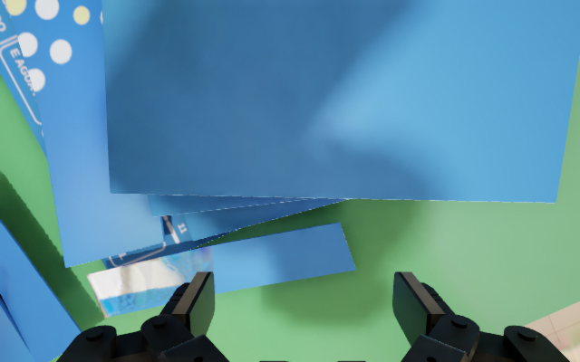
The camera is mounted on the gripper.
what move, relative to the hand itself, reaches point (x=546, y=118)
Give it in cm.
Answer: 16.2 cm to the right; 8.1 cm up; 7.2 cm forward
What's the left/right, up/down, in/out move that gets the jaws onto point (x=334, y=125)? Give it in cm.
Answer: 2.3 cm to the right; 7.6 cm up; 6.8 cm forward
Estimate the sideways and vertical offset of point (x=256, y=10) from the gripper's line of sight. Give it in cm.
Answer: 2.7 cm to the left; 14.6 cm up
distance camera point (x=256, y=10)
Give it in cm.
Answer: 20.3 cm
